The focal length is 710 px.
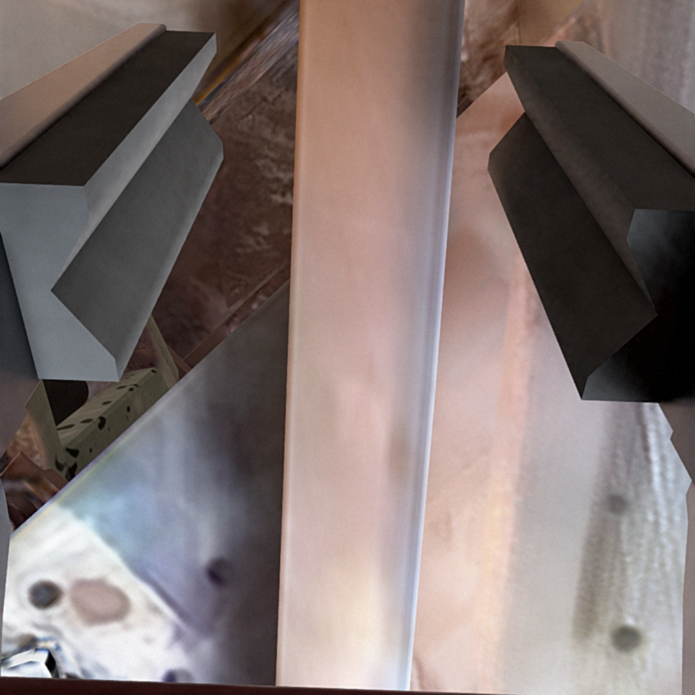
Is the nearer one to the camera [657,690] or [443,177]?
[443,177]

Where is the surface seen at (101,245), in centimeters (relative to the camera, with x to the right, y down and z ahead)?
(-2.5, -1.0, 7.1)

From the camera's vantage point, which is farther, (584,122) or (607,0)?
(607,0)

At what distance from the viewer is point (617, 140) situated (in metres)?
0.070

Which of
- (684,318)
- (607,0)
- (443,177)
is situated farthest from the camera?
(607,0)

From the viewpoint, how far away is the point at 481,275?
0.553 ft

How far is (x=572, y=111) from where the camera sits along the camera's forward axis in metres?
0.078

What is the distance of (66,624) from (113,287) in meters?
0.151

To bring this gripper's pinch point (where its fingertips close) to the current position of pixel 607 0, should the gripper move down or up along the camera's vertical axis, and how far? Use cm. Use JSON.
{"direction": "up", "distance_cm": 3.6}

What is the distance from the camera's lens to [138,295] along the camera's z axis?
73 mm

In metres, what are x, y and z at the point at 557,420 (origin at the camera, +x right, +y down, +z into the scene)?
(0.052, 0.018, 0.176)

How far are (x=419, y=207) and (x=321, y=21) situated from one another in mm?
32

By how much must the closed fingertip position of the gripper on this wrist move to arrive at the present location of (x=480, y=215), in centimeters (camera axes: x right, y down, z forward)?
(2.9, 0.9, 5.2)

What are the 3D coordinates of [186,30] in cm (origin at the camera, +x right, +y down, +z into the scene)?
(-3.6, -7.0, 15.8)

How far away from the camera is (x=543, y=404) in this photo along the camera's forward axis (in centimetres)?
17.5

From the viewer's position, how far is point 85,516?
0.595 ft

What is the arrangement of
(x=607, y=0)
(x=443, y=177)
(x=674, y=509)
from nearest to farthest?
1. (x=443, y=177)
2. (x=607, y=0)
3. (x=674, y=509)

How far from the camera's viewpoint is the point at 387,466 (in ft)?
0.381

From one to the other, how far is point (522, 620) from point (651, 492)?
4.7cm

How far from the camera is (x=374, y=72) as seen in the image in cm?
10.6

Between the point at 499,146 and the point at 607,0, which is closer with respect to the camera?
the point at 499,146

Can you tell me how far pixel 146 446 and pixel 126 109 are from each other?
0.389ft

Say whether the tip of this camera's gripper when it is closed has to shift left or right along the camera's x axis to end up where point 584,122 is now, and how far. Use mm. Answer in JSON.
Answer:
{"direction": "right", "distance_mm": 23}

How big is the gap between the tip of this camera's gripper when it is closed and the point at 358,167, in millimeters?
13

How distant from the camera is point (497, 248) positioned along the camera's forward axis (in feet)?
0.549

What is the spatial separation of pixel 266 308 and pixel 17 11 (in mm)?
85

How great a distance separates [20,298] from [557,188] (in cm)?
6.3
